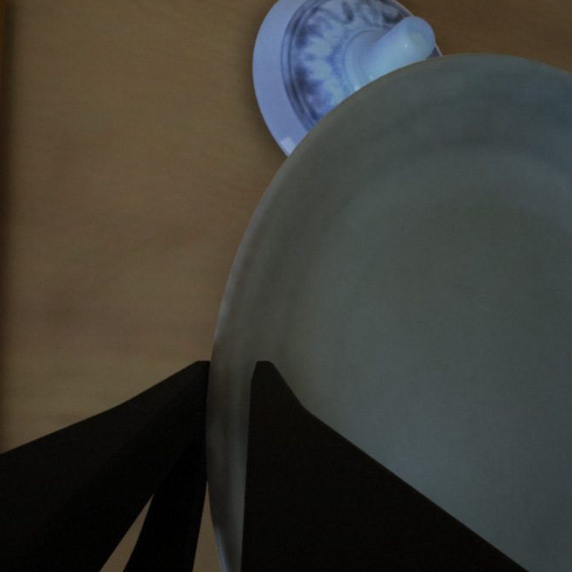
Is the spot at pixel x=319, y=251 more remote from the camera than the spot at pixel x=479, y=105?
No.
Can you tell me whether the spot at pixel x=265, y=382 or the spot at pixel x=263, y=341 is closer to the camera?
The spot at pixel x=265, y=382.
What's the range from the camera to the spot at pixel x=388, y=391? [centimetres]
Roughly 13.3cm.
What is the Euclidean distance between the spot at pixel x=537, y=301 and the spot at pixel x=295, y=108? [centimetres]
Roughly 10.1cm.
